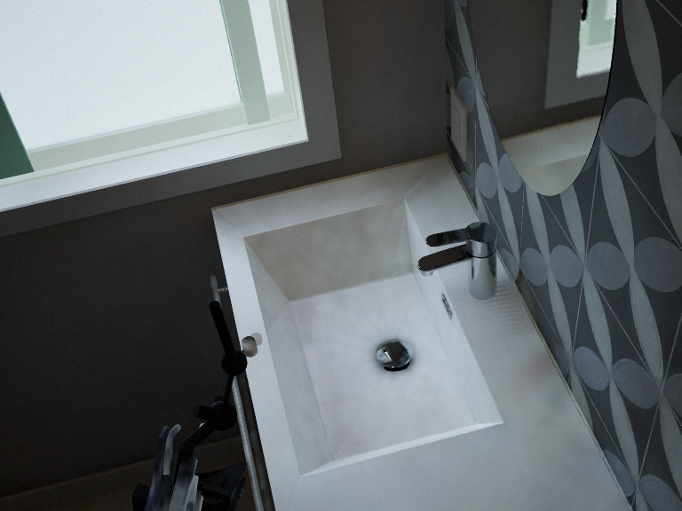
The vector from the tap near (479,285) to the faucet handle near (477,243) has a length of 0.10 metres.
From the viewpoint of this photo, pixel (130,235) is 1.86 metres away.
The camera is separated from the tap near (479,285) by 1.60 metres.
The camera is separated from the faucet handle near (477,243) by 1.53 metres.
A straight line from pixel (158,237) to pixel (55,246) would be 0.20 metres long.
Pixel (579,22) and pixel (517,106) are 0.30 metres apart.
